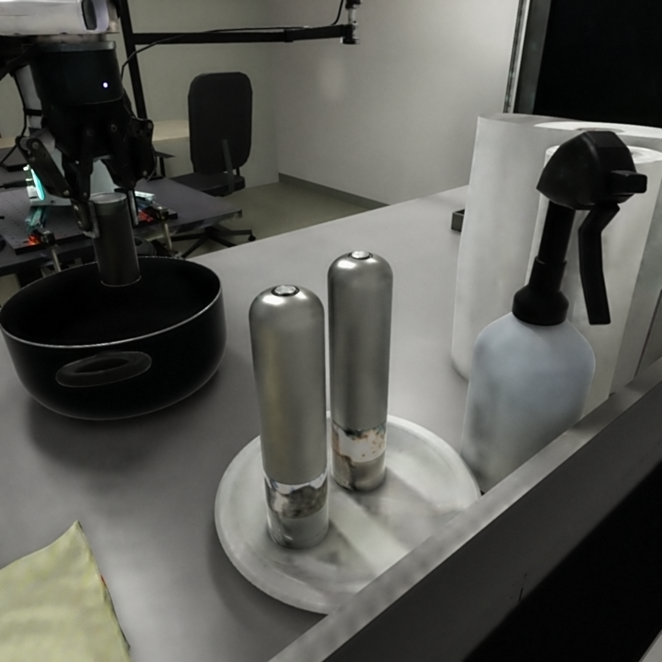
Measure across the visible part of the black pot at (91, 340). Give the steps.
True size: about 24.9 cm
Edge pixels: (20, 380), (222, 288)
Size in pixels = sqrt((222 - 20)^2 + (380 - 288)^2) = 222 px
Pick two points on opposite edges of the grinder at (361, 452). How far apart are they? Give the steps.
True size: about 4.9 cm
Edge pixels: (331, 451), (385, 454)
Size in pixels = sqrt((385 - 331)^2 + (454 - 451)^2) = 54 px
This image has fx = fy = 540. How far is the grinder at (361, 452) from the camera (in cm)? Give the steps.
Distance from the camera = focal length * true size / size in pixels = 540 * 4.9 / 54 = 49.0 cm
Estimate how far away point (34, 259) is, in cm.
91.8
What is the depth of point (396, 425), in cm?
54.2
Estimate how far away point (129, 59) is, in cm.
126.3
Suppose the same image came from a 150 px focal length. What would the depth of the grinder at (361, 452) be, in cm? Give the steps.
Distance from the camera = focal length * true size / size in pixels = 150 * 4.9 / 54 = 13.6 cm
